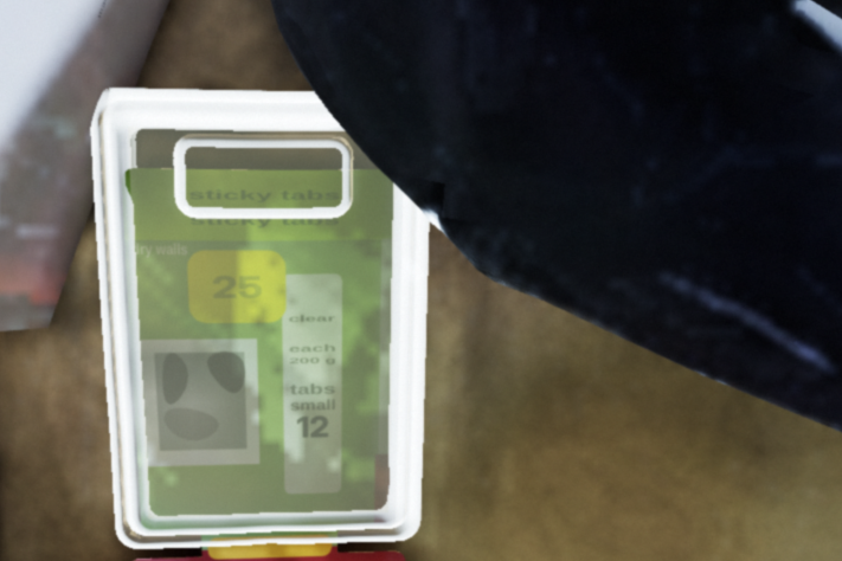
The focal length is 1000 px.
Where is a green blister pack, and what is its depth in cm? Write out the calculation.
Position in the image: (242, 309)
Edge pixels: (106, 393), (424, 376)
Apparent size = sqrt((424 - 106)^2 + (393 - 376)^2) = 318 px
True size ≈ 9.8 cm
Depth = focal length * true size / apparent size = 1000 * 9.8 / 318 = 30.8 cm
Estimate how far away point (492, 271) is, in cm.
23.9
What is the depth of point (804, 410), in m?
0.22
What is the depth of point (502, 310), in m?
0.32
